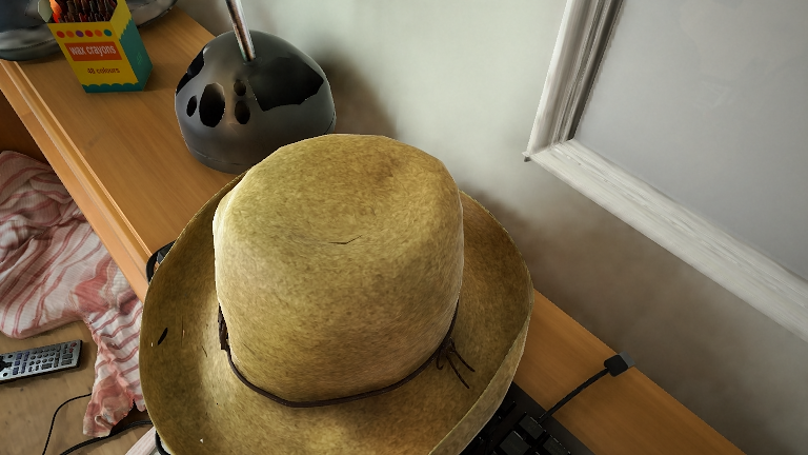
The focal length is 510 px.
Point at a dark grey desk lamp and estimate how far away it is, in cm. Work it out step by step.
Position in the image: (276, 98)
Opposite edges: (202, 163), (295, 46)
Span in pixels = sqrt((295 - 202)^2 + (163 - 46)^2) = 149 px
True span ≈ 15.1 cm
Distance = focal length * true span / span in pixels = 510 * 15.1 / 149 = 51.7 cm
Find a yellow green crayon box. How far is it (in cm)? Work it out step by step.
Position in the image: (118, 50)
Opposite edges: (65, 56), (136, 26)
Span in pixels = sqrt((136 - 65)^2 + (56 - 26)^2) = 77 px
True span ≈ 8.2 cm
Distance = focal length * true span / span in pixels = 510 * 8.2 / 77 = 54.3 cm
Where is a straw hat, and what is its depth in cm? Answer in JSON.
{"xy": [319, 273], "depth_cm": 26.2}
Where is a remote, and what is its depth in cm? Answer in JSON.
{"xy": [44, 363], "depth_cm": 81.1}
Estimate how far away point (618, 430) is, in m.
0.349
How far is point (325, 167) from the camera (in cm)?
33.5
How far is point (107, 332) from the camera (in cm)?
85.2
